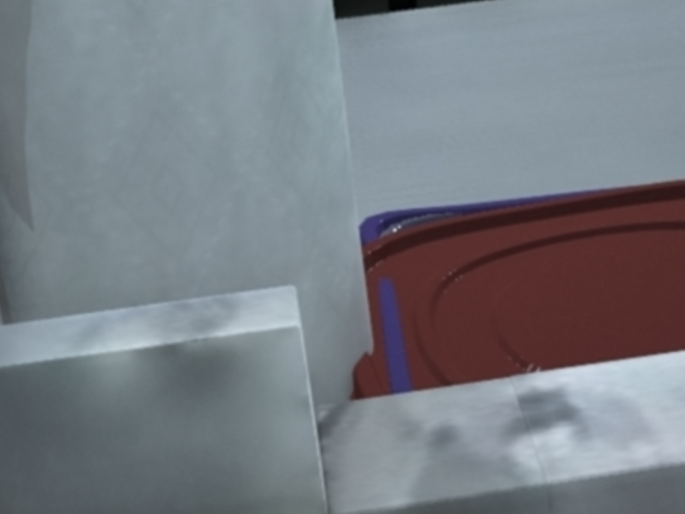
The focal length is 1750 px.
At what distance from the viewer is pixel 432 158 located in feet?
2.870

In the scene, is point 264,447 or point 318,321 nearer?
point 264,447

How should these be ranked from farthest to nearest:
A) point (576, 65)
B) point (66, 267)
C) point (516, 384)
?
point (576, 65) → point (66, 267) → point (516, 384)

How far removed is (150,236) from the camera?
1.410ft

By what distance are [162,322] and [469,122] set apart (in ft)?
1.913

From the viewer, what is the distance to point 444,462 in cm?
37.4

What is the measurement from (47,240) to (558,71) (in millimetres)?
589

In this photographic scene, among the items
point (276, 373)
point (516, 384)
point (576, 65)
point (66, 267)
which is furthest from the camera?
point (576, 65)

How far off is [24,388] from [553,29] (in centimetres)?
75.0

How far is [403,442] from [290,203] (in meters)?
0.090

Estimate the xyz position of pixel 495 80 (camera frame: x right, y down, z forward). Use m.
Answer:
(0.085, -0.099, 0.974)

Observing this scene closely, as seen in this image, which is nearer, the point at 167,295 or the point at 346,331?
the point at 167,295

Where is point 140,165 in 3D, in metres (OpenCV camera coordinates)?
(-0.048, -0.022, 0.422)

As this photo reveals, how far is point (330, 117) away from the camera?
1.514ft

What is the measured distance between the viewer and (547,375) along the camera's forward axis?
403 mm

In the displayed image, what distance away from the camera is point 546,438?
0.377 meters

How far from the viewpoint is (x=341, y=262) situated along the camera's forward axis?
18.65 inches

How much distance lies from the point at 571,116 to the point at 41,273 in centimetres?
51.8

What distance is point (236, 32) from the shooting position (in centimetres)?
42.3

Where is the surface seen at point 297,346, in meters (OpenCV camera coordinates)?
(-0.009, 0.017, 0.342)

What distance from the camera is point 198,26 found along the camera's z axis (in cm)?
41.6

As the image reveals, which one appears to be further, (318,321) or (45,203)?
(318,321)

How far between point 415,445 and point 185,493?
56 millimetres
